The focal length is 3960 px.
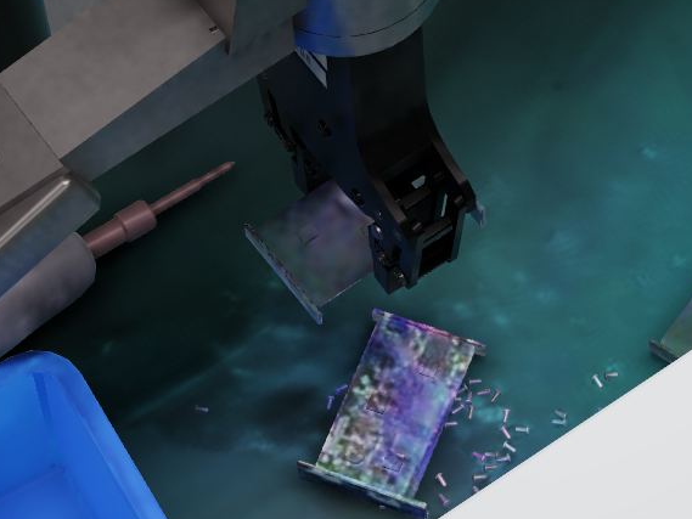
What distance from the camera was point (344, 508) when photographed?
129.9 centimetres

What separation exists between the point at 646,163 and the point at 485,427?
0.113 metres

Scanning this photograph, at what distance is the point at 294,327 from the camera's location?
133.1 centimetres

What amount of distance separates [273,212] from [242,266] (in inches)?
0.91

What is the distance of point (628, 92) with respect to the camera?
136.7 centimetres

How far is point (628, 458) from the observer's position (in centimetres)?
73.0

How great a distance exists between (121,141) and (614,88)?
332mm

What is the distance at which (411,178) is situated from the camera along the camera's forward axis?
1190 millimetres

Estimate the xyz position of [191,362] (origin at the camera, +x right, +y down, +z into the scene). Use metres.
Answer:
(-0.052, 0.035, 1.326)

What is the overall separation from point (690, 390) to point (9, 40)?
727 mm

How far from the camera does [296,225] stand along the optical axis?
1.243 metres

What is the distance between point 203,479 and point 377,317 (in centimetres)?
8.0

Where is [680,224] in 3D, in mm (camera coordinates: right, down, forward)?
(113, -12, 1342)

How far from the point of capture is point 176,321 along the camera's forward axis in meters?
1.334

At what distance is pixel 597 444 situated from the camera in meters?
0.732

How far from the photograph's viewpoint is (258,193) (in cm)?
135.5

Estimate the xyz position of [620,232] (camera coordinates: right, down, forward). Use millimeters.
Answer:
(93, -9, 1341)
